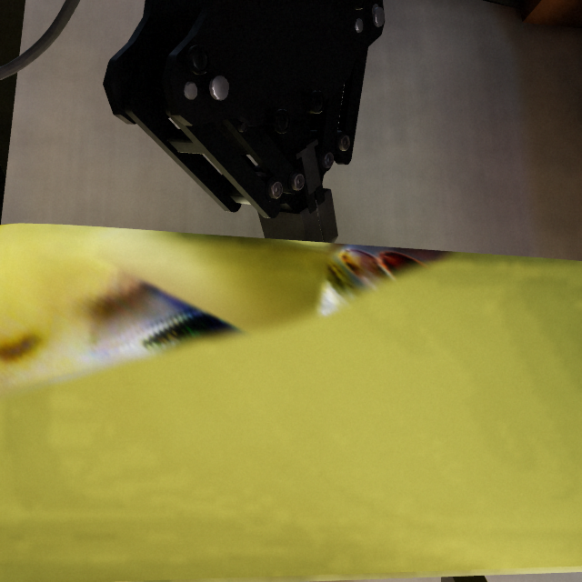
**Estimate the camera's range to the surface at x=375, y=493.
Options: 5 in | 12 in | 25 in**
5 in

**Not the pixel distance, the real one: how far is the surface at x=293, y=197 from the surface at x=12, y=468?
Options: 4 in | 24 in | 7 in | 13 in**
4 in

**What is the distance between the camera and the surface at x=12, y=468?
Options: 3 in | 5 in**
5 in

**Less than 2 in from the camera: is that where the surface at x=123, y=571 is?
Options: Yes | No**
No

